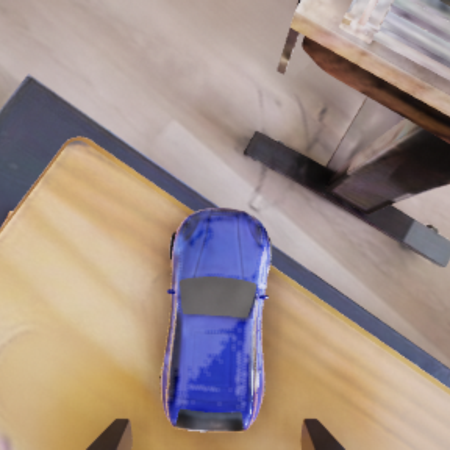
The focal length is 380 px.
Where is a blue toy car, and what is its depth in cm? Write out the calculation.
Location: (230, 333)
Endpoints: (210, 432), (220, 208)
Size in the image = √((220 - 210)² + (432 - 208)²) = 224 px
True size ≈ 6.6 cm
Distance = focal length × true size / size in the image = 380 × 6.6 / 224 = 11.2 cm
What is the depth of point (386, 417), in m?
0.129
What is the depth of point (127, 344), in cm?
13.0
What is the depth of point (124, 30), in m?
1.131
